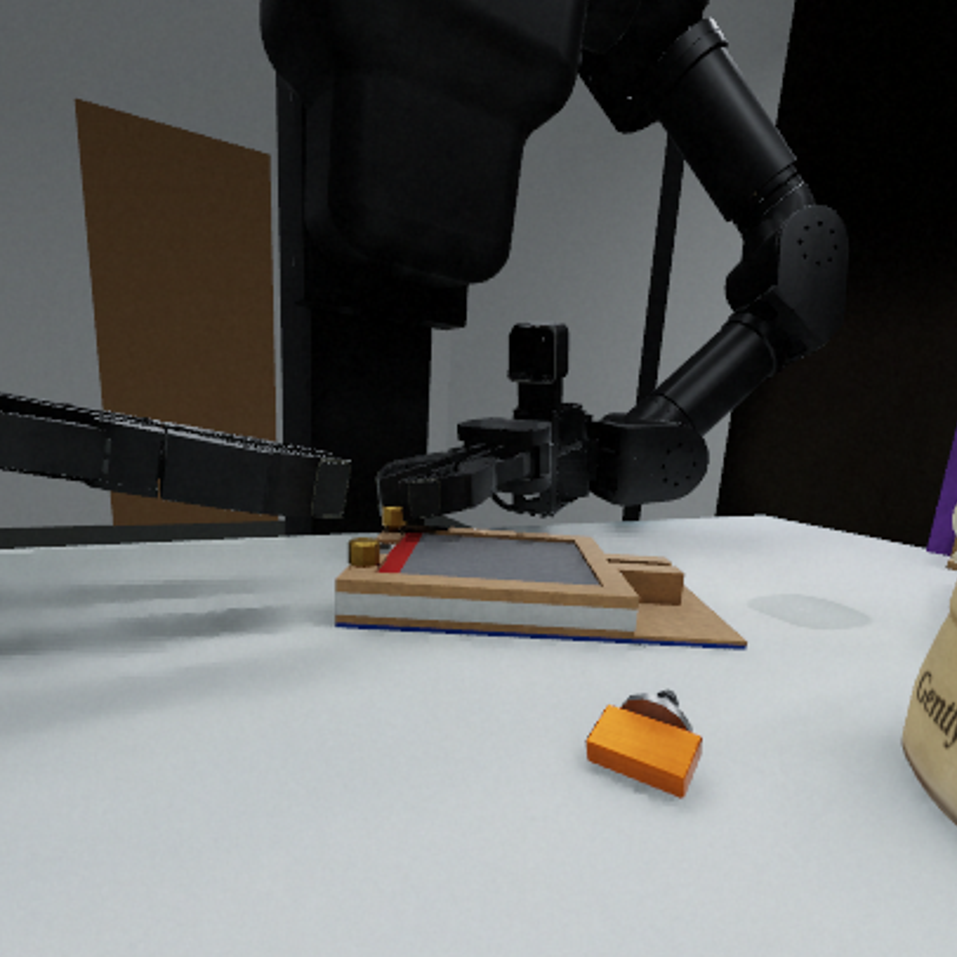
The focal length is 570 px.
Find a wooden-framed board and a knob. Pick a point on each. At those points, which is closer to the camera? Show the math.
Wooden-framed board: at (628, 592), depth ≈ 28.6 cm
Knob: at (651, 722), depth ≈ 18.2 cm
Depths: 18.2 < 28.6
Closer: knob
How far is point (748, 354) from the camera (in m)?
0.603
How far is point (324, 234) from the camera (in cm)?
54.0
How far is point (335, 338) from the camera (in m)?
0.659
